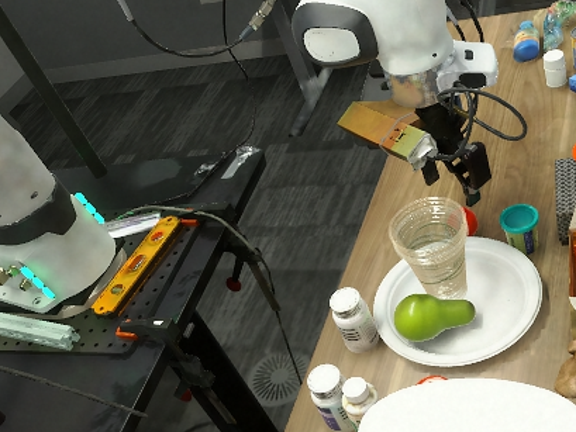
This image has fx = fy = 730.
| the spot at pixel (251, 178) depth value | 1.252 m |
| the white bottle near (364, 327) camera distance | 0.916 m |
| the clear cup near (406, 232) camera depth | 0.929 m |
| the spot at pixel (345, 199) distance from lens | 2.945 m |
